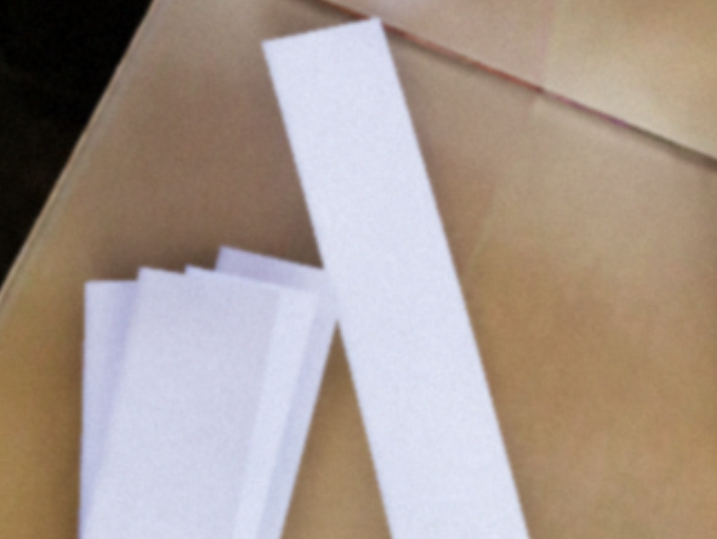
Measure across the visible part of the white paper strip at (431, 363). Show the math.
True size ≈ 1.9 cm
Edge pixels: (354, 383), (478, 352)
Size in pixels = √((478 − 354)² + (383 − 352)²) = 128 px
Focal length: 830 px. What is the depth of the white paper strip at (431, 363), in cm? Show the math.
Distance from the camera = focal length × true size / size in pixels = 830 × 1.9 / 128 = 12.3 cm
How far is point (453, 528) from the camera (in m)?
0.117
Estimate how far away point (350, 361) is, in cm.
12.1
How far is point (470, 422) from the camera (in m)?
0.120
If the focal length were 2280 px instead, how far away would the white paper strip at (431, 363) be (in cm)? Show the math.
Distance from the camera = focal length × true size / size in pixels = 2280 × 1.9 / 128 = 33.8 cm
